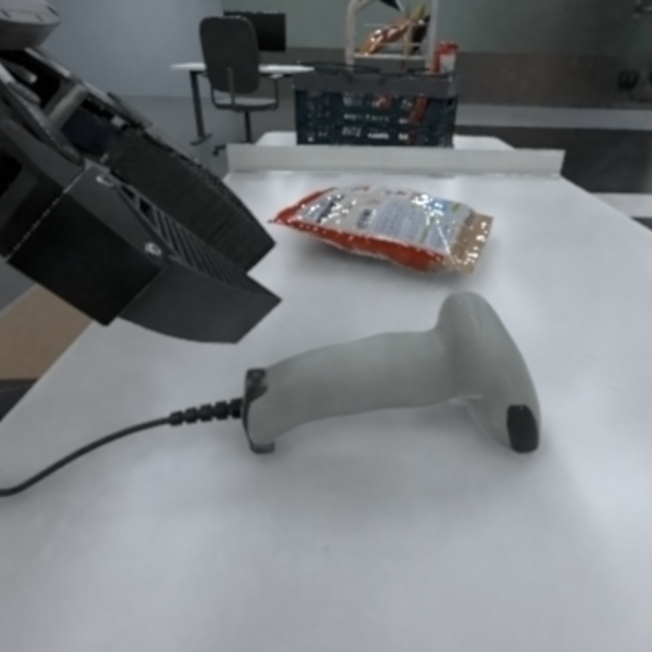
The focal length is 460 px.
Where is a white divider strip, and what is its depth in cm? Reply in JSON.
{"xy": [395, 156], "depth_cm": 82.0}
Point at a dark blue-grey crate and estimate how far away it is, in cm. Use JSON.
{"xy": [381, 80], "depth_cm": 83.2}
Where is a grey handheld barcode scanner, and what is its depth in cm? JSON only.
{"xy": [479, 351], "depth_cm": 22.2}
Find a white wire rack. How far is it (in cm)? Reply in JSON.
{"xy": [350, 26], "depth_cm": 142.8}
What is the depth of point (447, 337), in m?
0.236
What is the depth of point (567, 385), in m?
0.314
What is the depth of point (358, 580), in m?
0.195
